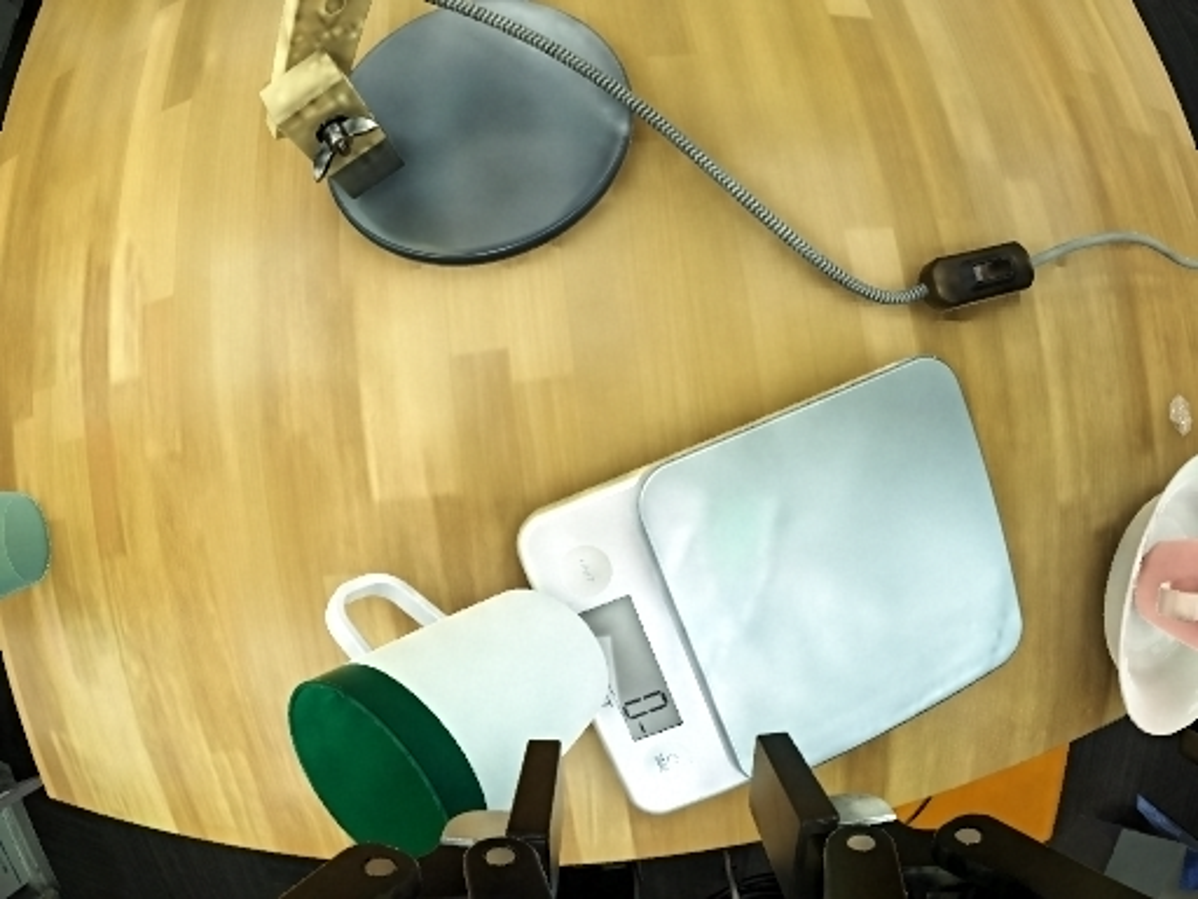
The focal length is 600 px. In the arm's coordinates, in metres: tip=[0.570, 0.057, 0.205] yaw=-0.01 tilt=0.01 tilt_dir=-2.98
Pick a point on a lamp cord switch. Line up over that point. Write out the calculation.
Lamp cord switch: at (974, 284)
Where the gripper would land: (635, 635)
Offset right in the picture ≈ 0.157 m
Offset up in the picture ≈ 0.150 m
Picture right, in the arm's axes = (cos(yaw), sin(yaw)) = (cos(-0.01), sin(-0.01)) = (1.000, -0.010)
Picture up, in the arm's axes = (-sin(yaw), cos(yaw)) = (0.010, 1.000)
Move = offset right × picture right + offset up × picture up = 0.157 × (1.000, -0.010) + 0.150 × (0.010, 1.000) = (0.159, 0.148) m
New position = tip + move = (0.570, 0.057) + (0.159, 0.148) = (0.729, 0.205) m
Distance to move = √(0.159² + 0.148²) = 0.217 m
Already lined up (within 0.02 m)? 0.217 ≥ 0.02, so no
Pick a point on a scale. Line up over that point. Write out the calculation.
Scale: at (829, 628)
Where the gripper would land: (635, 635)
Offset right in the picture ≈ 0.079 m
Offset up in the picture ≈ 0.002 m
Picture right, in the arm's axes = (cos(yaw), sin(yaw)) = (cos(-0.01), sin(-0.01)) = (1.000, -0.010)
Picture up, in the arm's axes = (-sin(yaw), cos(yaw)) = (0.010, 1.000)
Move = offset right × picture right + offset up × picture up = 0.079 × (1.000, -0.010) + 0.002 × (0.010, 1.000) = (0.079, 0.001) m
New position = tip + move = (0.570, 0.057) + (0.079, 0.001) = (0.649, 0.058) m
Distance to move = √(0.079² + 0.001²) = 0.079 m
Already lined up (within 0.02 m)? 0.079 ≥ 0.02, so no
